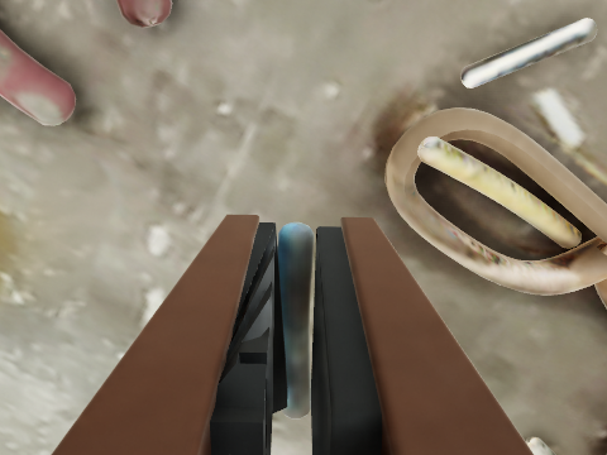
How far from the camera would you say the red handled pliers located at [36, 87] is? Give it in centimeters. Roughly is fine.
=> around 10 centimeters
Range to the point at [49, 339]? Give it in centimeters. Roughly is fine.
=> around 13 centimeters
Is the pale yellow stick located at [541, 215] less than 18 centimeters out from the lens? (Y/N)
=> Y
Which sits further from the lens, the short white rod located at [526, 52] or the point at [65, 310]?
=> the point at [65, 310]
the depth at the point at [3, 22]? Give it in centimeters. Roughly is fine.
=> around 11 centimeters
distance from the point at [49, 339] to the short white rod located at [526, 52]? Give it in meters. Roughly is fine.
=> around 0.13 meters
